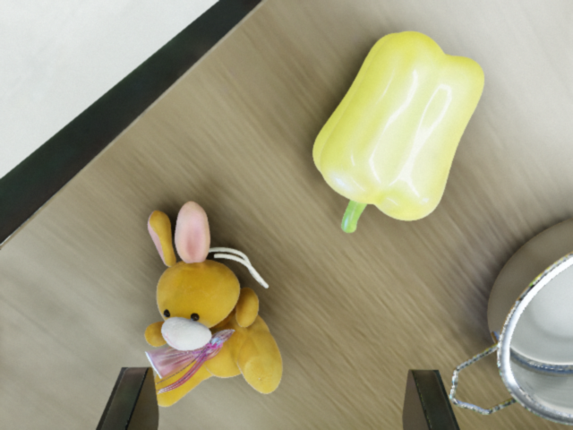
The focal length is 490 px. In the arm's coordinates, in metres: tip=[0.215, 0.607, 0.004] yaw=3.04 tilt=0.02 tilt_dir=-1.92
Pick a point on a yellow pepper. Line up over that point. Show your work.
Yellow pepper: pixel (371, 159)
Spot straight below the gripper: (281, 235)
Error right in the picture ≈ 0.028 m
Error up in the picture ≈ 0.050 m
Picture right, in the arm's axes = (cos(yaw), sin(yaw)) = (cos(3.04), sin(3.04)) = (-0.995, 0.101)
Picture up, in the arm's axes = (-sin(yaw), cos(yaw)) = (-0.101, -0.995)
Move = error right · picture right + error up · picture up = 0.028 · (-0.995, 0.101) + 0.050 · (-0.101, -0.995) = (-0.033, -0.047) m
New position = tip + move = (0.215, 0.607) + (-0.033, -0.047) = (0.182, 0.560) m
Distance to move = √((-0.033)² + (-0.047)²) = 0.057 m
Lined up before moving (within 0.02 m)? 0.057 ≥ 0.02, so no
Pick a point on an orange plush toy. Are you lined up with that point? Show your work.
Orange plush toy: pixel (239, 345)
Spot straight below the gripper: (281, 235)
Error right in the picture ≈ -0.017 m
Error up in the picture ≈ -0.036 m
Picture right, in the arm's axes = (cos(yaw), sin(yaw)) = (cos(3.04), sin(3.04)) = (-0.995, 0.101)
Picture up, in the arm's axes = (-sin(yaw), cos(yaw)) = (-0.101, -0.995)
Move = error right · picture right + error up · picture up = -0.017 · (-0.995, 0.101) + (-0.036) · (-0.101, -0.995) = (0.021, 0.034) m
New position = tip + move = (0.215, 0.607) + (0.021, 0.034) = (0.236, 0.641) m
Distance to move = √(0.021² + 0.034²) = 0.040 m
Lined up (within 0.02 m)? 0.040 ≥ 0.02, so no
